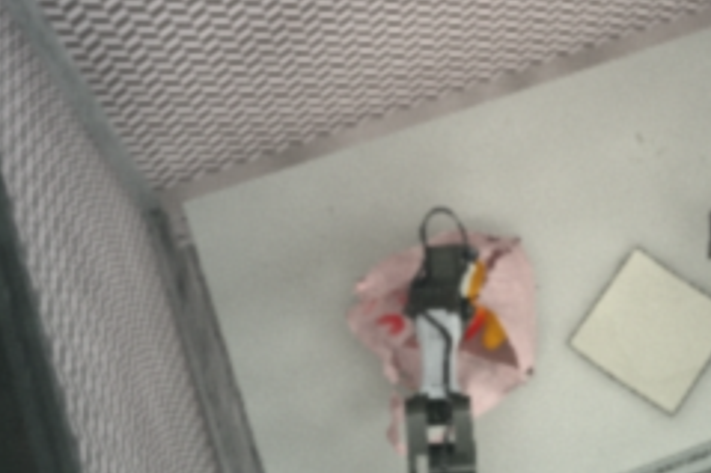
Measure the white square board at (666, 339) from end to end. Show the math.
Actual size ≈ 20.7 cm
Endpoints: (601, 296), (704, 365)
Apparent size = √((704 − 601)² + (365 − 296)²) = 124 px
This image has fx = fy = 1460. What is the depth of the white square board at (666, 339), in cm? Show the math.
Depth = focal length × actual size / apparent size = 1460 × 20.7 / 124 = 243.7 cm
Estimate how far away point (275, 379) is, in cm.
243.5
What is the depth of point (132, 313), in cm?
200.2
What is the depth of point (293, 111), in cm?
246.1
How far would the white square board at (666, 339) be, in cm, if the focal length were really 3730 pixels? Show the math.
Depth = focal length × actual size / apparent size = 3730 × 20.7 / 124 = 622.7 cm
